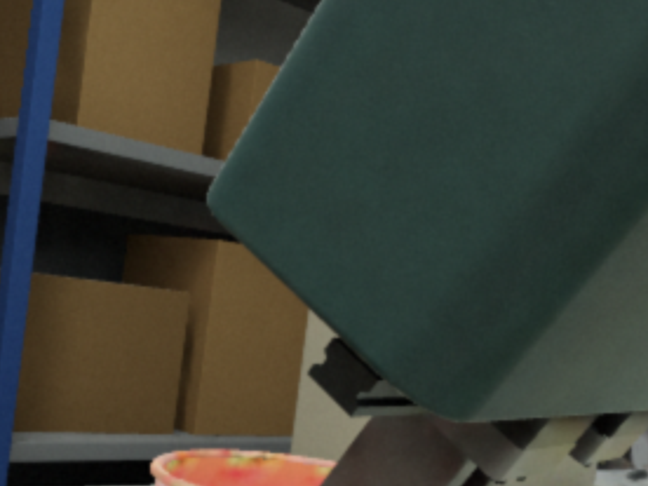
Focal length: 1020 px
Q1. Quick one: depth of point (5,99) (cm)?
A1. ~202.1 cm

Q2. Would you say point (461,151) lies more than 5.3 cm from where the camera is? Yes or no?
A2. Yes

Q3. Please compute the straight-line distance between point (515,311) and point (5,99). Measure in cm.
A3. ~205.1 cm

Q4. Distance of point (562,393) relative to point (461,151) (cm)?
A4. ~3.8 cm

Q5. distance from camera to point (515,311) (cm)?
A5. ~10.0 cm

